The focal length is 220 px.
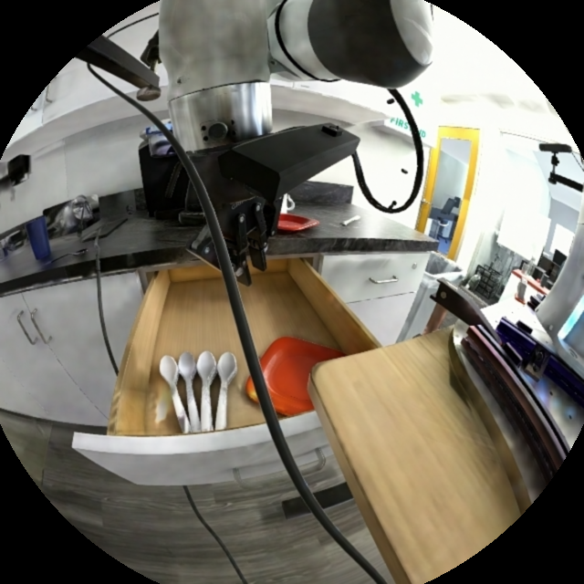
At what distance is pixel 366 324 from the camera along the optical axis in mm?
743

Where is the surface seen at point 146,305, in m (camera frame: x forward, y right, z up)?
(0.351, -0.272, -0.025)

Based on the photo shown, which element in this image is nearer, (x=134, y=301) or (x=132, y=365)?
(x=132, y=365)

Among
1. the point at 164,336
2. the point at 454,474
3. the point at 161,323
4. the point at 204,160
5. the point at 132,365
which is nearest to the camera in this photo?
the point at 454,474

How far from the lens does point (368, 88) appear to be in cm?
55.0

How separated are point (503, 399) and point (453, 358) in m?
0.07

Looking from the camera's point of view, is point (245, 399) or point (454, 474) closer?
point (454, 474)

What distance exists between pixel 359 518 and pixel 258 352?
0.86 m

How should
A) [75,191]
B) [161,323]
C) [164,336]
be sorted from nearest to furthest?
[164,336], [161,323], [75,191]

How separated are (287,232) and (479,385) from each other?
477 millimetres

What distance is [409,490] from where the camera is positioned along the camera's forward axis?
0.07m

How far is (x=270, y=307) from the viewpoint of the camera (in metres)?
0.50

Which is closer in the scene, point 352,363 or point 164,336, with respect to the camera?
point 352,363

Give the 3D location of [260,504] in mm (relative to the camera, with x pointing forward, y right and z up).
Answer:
(571, -123, -826)

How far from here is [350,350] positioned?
377 mm

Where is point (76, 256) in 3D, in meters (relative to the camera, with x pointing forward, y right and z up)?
(0.347, -0.522, 0.085)

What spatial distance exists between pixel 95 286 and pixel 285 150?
0.53m

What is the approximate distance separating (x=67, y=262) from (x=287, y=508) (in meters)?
0.99

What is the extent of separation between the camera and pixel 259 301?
52.3cm

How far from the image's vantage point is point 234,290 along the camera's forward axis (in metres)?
0.06

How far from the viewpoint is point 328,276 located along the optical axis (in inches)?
22.63

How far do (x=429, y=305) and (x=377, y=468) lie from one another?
103.1 cm

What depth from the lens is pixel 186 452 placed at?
0.14 meters
